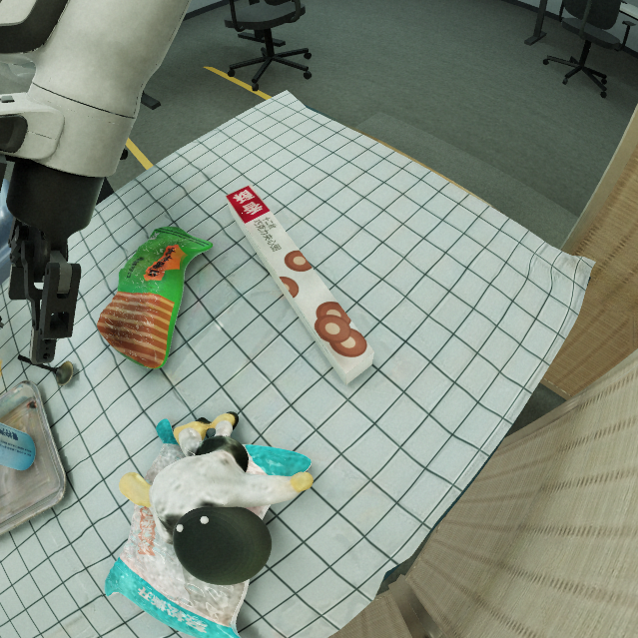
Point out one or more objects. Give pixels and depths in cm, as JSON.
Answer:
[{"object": "snack bag", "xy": [149, 323], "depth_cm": 40.8}]

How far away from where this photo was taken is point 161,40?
17.8cm

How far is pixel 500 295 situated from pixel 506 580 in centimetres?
40.3

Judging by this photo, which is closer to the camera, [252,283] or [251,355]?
[251,355]

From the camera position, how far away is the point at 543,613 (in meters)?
0.26

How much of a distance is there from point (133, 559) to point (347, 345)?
0.31m

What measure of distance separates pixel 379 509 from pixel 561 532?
0.24 metres

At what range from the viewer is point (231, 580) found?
23.2cm

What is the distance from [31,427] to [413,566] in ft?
3.06

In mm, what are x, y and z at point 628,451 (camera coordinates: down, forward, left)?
(160, 291, -331)

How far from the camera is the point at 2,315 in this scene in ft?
1.55

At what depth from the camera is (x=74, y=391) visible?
1.348 ft

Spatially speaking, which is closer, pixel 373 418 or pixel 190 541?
pixel 190 541

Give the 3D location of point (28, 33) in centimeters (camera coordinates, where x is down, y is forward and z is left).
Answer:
(-16.7, 12.9, 18.3)

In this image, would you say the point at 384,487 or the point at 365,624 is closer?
the point at 384,487

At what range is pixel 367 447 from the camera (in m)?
0.37

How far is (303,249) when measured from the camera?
49.3cm

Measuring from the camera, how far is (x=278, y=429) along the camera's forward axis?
1.264 feet
